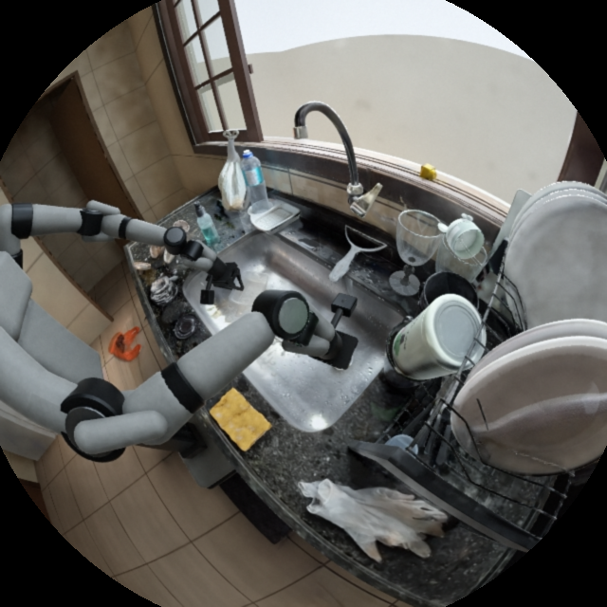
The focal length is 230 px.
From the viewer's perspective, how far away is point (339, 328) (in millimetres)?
621

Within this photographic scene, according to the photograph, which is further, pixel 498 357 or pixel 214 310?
pixel 214 310

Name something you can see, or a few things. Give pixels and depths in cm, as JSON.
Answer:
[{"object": "white soap dish", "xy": [277, 220], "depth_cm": 69.1}, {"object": "black dish rack", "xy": [428, 483], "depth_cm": 12.1}]

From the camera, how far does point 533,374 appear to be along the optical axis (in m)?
0.116

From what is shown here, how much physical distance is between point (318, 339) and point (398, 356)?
13.4 cm

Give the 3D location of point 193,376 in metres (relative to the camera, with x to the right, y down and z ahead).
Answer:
(-0.118, 0.078, 0.220)

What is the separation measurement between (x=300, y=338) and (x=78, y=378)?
0.501m

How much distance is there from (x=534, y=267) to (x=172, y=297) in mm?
797

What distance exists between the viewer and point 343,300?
1.473ft

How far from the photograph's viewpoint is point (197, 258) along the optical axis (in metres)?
0.575

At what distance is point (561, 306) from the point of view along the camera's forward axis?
0.182m

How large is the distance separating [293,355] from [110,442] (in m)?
0.486

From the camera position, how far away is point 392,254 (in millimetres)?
548

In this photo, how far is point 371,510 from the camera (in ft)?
0.829

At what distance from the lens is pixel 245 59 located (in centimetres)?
43.2

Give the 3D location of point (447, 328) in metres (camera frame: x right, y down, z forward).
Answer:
(0.158, 0.028, 0.220)

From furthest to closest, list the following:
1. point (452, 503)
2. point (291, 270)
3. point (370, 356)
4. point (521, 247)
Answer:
point (291, 270) → point (370, 356) → point (521, 247) → point (452, 503)

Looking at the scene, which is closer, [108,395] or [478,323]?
[108,395]
